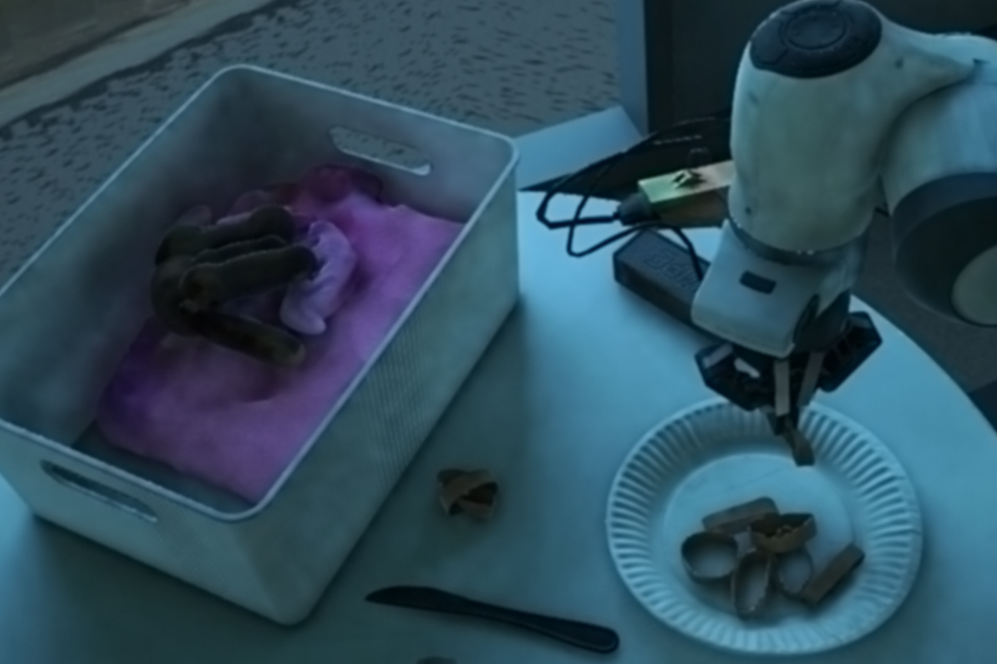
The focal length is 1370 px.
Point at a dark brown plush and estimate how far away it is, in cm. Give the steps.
Position in the image: (191, 284)
Edges: (154, 269), (285, 286)
Apparent span = √((285 − 154)² + (286 − 269)²) = 132 px
Actual span ≈ 10.4 cm
Depth = focal length × actual span ÷ apparent span = 1370 × 10.4 ÷ 132 = 107.9 cm
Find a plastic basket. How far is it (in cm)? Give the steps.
Position in the image: (16, 344)
Edges: (86, 537), (378, 100)
Apparent span = √((378 − 86)² + (537 − 100)²) = 526 px
Actual span ≈ 40.9 cm
Depth = focal length × actual span ÷ apparent span = 1370 × 40.9 ÷ 526 = 106.5 cm
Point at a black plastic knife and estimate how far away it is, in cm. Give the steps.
Position in the image: (571, 633)
Edges: (377, 589), (619, 643)
Apparent span = √((619 − 377)² + (643 − 589)²) = 248 px
Actual span ≈ 18.1 cm
Depth = focal length × actual span ÷ apparent span = 1370 × 18.1 ÷ 248 = 100.0 cm
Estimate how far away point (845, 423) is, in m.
1.037
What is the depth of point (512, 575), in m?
0.996
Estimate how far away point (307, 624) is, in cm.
98.2
